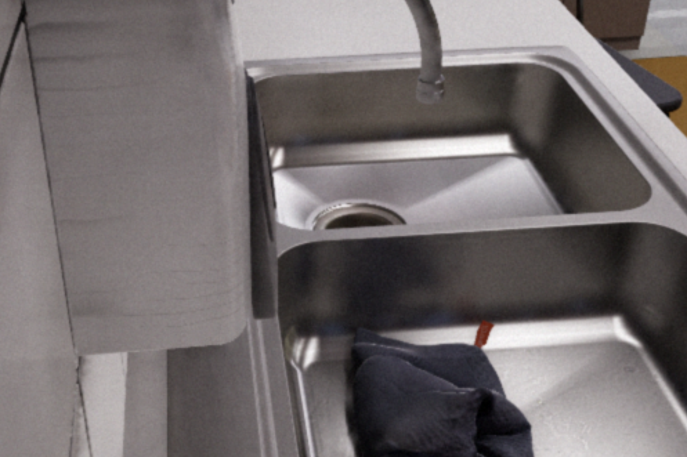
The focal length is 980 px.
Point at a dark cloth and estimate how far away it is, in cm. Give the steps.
Position in the image: (437, 420)
Edges: (355, 425), (525, 416)
Size in pixels = √((525 - 355)² + (425 - 416)²) = 170 px
Real size ≈ 15.2 cm
Distance from the camera = focal length × real size / size in pixels = 980 × 15.2 / 170 = 87.6 cm
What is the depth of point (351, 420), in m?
0.933
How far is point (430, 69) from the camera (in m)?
0.778
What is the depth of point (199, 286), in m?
0.499
